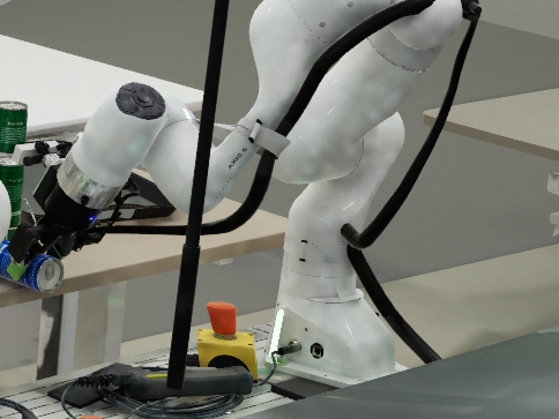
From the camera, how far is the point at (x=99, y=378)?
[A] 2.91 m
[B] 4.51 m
[B]
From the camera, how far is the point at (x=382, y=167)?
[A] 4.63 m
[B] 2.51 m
[A]
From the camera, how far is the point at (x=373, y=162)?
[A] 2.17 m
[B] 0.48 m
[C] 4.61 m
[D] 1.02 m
[C]
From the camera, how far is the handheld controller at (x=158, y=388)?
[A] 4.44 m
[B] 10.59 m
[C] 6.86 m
[A]
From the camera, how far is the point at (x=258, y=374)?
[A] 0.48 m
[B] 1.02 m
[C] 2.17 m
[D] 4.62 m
[D]
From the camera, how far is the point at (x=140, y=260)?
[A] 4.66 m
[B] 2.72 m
[A]
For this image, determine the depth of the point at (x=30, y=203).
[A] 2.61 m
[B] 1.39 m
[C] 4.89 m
[C]
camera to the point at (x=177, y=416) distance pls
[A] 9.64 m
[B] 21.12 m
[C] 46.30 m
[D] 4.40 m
[D]
